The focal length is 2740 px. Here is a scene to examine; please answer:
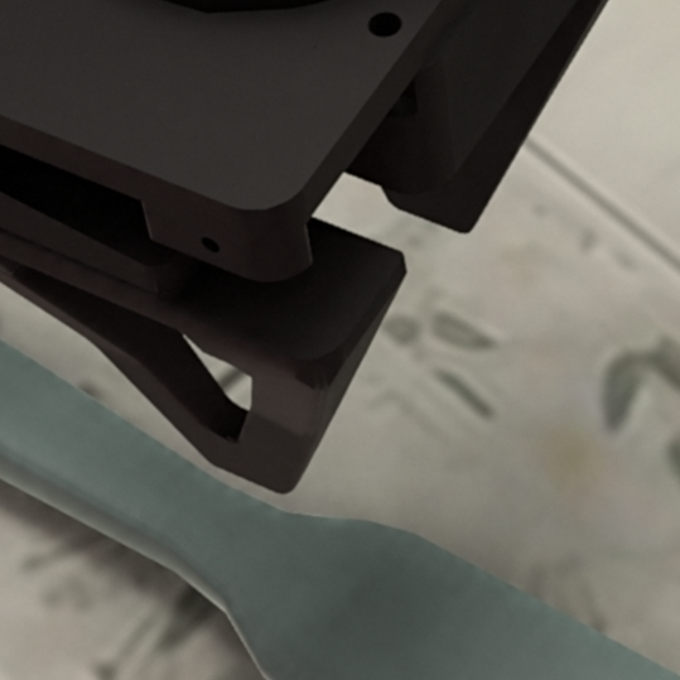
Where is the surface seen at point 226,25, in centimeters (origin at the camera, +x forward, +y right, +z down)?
(31.8, -1.3, -3.6)

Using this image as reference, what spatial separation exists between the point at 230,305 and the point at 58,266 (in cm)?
2.3

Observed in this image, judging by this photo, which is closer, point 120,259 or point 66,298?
point 120,259

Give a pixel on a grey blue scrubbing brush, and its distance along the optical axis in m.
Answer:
(406, 656), 0.447 m

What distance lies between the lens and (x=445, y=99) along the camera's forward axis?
326 millimetres

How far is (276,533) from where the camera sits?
0.46 m

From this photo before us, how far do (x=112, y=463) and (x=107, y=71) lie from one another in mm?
159

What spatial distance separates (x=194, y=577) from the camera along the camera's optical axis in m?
0.46

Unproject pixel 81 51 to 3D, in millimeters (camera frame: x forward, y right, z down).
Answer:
(318, -30, -33)

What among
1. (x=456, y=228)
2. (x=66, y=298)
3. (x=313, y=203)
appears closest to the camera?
(x=313, y=203)

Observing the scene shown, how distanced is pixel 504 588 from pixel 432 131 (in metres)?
0.14

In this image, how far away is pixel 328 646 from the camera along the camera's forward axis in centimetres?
44.9

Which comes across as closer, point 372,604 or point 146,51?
point 146,51

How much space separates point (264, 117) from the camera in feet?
1.01

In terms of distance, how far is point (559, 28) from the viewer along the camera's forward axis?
0.38 metres

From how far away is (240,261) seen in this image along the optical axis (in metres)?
0.31

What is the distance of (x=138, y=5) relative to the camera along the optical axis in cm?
32.2

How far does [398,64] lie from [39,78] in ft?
0.14
